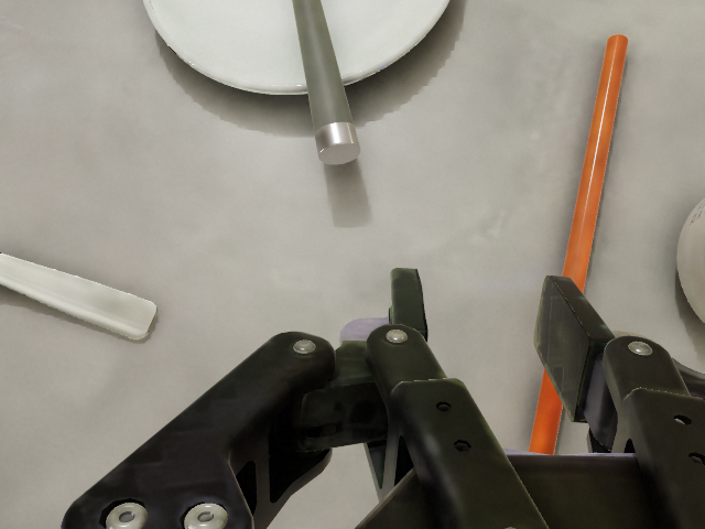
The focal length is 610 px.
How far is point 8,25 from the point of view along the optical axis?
27.7 cm

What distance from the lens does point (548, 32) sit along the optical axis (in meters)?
0.258

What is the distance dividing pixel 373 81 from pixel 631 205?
11.5cm

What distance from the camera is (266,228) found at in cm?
24.0

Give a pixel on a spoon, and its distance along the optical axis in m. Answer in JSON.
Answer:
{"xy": [324, 67], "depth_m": 0.230}

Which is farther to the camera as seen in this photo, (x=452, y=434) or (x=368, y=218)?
(x=368, y=218)

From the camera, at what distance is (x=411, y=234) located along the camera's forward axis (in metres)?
0.236

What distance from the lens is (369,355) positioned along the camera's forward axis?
119 mm

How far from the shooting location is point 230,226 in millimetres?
241

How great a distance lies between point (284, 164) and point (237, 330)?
0.070 meters

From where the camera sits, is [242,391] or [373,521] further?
[242,391]

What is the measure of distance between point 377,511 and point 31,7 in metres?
0.292

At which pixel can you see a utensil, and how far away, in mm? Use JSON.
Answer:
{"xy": [131, 308], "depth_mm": 231}

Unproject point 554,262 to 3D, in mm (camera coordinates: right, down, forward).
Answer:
(76, -1, 229)

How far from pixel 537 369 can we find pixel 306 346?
0.129m

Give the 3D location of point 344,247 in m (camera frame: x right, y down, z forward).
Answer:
(-0.003, -0.007, 0.236)

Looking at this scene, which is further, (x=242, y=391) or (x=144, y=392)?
(x=144, y=392)

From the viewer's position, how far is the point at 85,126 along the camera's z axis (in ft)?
0.850

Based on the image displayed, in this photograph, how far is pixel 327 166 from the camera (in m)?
0.246
